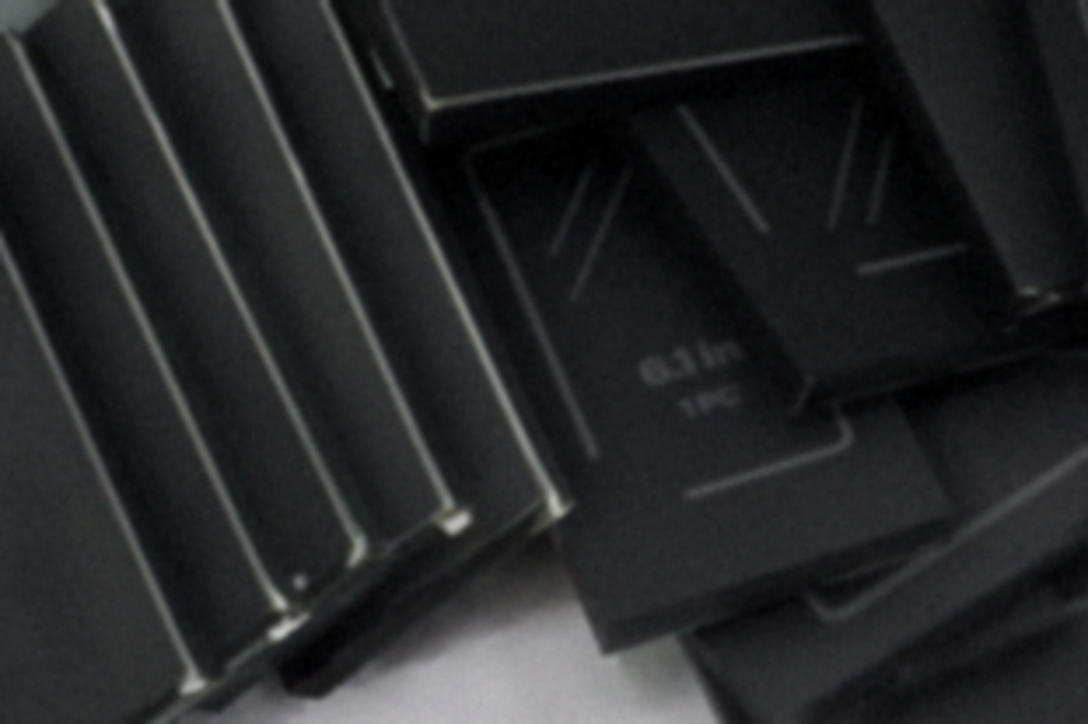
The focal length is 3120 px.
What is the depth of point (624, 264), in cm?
81.7
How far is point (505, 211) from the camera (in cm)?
82.6
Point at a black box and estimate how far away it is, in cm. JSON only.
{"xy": [278, 389], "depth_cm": 77.0}
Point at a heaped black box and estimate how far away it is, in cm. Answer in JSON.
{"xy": [886, 295], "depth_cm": 79.0}
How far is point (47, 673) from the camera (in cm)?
75.5
